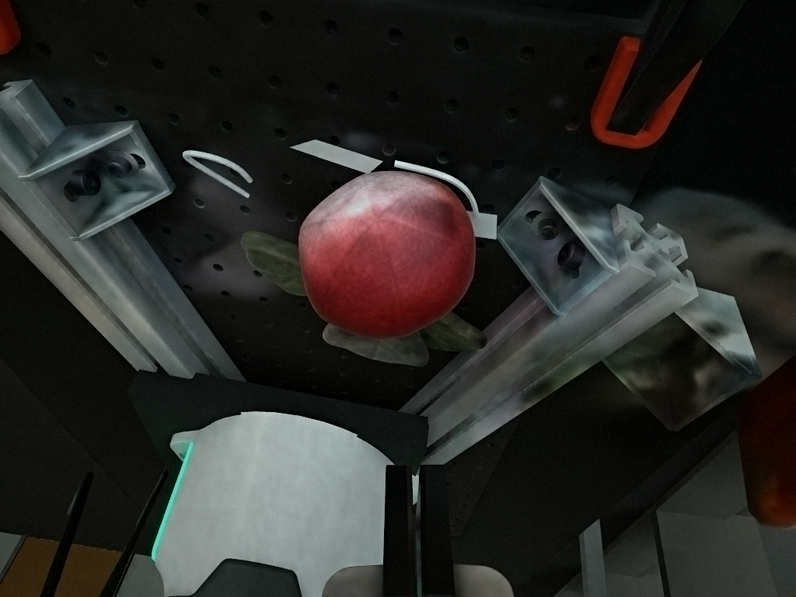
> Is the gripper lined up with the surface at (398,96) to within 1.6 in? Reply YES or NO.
NO
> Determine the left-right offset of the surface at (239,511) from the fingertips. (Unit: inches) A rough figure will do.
4 in to the left
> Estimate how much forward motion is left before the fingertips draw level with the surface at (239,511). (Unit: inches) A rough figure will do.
5 in
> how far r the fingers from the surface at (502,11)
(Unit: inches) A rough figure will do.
7 in
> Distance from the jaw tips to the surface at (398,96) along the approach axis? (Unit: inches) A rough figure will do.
5 in
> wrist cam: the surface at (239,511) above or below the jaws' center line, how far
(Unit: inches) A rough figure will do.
5 in down
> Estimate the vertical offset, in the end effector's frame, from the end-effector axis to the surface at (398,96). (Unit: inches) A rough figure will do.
3 in up
